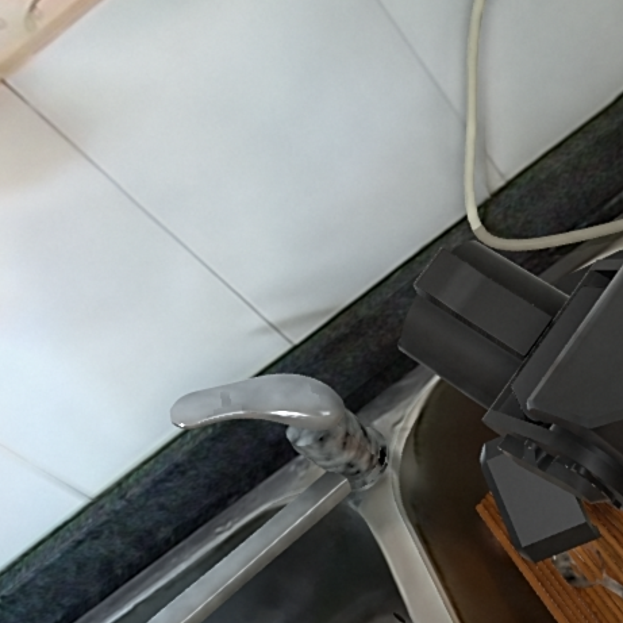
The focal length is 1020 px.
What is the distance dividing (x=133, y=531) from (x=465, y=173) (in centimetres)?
38.5

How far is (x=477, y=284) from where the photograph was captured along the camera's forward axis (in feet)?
1.287

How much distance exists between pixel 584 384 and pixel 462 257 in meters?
0.115

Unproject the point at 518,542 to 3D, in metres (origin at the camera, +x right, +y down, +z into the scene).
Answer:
(0.099, 0.111, 0.494)

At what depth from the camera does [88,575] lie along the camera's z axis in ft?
2.755

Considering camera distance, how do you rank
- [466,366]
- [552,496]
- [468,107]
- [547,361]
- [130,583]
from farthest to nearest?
1. [130,583]
2. [468,107]
3. [552,496]
4. [466,366]
5. [547,361]

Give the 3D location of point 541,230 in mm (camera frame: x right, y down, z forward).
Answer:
(173, -61, 760)

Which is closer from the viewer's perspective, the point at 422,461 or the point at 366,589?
the point at 422,461

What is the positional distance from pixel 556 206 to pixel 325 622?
403 millimetres

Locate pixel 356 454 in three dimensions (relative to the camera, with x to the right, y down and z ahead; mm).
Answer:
(32, 100, 725)

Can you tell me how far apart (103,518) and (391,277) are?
290 mm

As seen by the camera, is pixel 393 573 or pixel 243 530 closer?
pixel 393 573

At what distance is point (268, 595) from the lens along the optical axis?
851mm

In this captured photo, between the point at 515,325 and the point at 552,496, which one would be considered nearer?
the point at 515,325

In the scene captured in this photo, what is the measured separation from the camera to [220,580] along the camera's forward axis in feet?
2.182

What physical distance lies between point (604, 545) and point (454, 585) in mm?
119

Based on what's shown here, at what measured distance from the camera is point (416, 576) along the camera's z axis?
684 millimetres

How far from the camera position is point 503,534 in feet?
2.464

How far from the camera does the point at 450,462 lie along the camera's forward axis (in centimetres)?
79.5

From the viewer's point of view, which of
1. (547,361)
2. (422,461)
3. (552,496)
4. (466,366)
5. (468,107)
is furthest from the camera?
(422,461)

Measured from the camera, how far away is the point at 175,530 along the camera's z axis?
2.743ft

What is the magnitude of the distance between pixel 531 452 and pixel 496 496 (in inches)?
6.69

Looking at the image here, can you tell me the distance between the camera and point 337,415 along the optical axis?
696 millimetres
